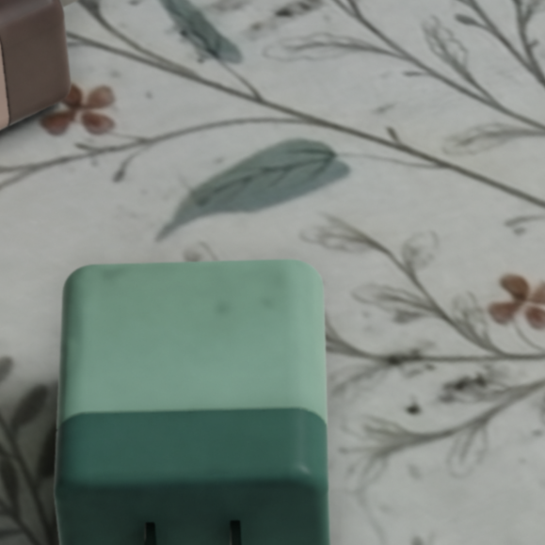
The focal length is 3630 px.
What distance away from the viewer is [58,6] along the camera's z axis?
607mm

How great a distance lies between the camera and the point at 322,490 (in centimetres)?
53.6

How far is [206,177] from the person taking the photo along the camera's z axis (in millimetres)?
613

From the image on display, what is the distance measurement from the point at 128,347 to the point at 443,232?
0.075m

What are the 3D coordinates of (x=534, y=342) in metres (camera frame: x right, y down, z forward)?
(0.042, 0.011, 0.585)

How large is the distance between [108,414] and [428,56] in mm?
119

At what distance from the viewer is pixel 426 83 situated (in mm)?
627

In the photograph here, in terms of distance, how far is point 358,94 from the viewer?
625mm

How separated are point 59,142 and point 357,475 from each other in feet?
0.295

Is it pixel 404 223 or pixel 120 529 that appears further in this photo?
pixel 404 223

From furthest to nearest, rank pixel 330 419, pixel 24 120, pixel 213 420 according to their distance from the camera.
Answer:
1. pixel 24 120
2. pixel 330 419
3. pixel 213 420

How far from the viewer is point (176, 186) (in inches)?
24.07

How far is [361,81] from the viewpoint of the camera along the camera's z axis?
2.058 ft

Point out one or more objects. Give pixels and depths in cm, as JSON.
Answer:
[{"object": "green plug", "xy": [153, 401], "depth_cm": 54.3}]

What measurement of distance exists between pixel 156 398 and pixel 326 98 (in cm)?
9.9

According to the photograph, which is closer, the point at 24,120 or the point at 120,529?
the point at 120,529

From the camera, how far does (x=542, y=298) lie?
59.2 cm

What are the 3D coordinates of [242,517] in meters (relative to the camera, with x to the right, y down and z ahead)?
(-0.004, 0.036, 0.539)
